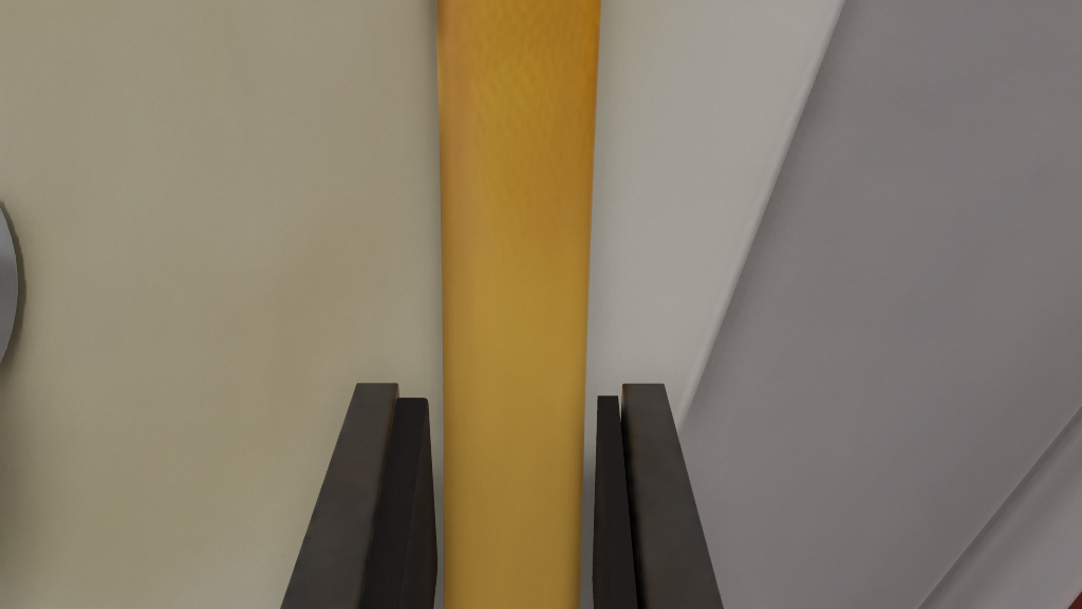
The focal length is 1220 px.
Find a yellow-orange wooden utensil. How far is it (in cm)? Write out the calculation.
Pixel: (497, 434)
Edge pixels: (441, 304), (588, 304)
Size in the image = 588 - 441 = 147 px
Real size: about 1.5 cm
Depth = focal length * real size / size in the image = 1220 * 1.5 / 147 = 12.4 cm
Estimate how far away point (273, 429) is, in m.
0.163
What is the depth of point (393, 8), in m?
0.166
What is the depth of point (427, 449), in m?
0.119
